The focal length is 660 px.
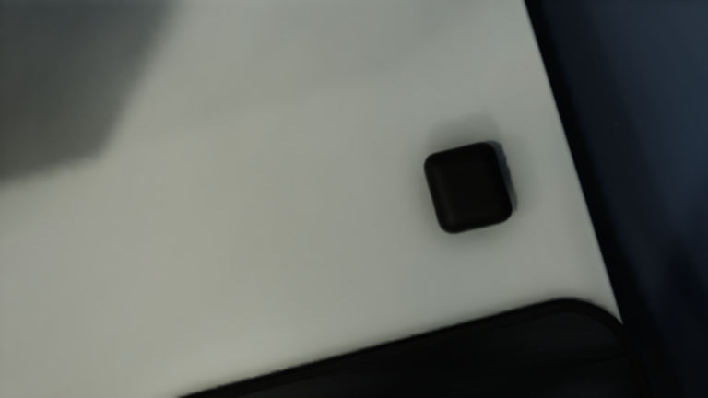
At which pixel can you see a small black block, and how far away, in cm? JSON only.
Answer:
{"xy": [485, 199], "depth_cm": 17.1}

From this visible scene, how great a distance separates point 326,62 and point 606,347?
11.0 centimetres

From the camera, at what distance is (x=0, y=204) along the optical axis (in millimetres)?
197

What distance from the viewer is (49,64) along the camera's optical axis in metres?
0.201

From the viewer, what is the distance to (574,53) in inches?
9.54

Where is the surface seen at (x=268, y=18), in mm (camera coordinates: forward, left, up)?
(197, 25, 54)

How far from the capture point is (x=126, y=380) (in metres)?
0.187

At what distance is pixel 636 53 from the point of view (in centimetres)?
19.4

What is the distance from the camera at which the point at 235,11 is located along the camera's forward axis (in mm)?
198

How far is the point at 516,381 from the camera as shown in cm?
17.4

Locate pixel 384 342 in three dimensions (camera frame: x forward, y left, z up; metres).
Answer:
(0.182, -0.009, -0.039)

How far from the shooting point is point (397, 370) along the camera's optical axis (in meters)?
0.177

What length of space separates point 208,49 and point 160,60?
0.049 ft

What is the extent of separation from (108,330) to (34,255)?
32 millimetres

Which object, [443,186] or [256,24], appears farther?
[256,24]

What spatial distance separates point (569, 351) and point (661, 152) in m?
0.072

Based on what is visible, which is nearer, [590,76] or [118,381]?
[118,381]

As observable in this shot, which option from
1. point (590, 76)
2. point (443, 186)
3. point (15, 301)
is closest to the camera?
point (443, 186)
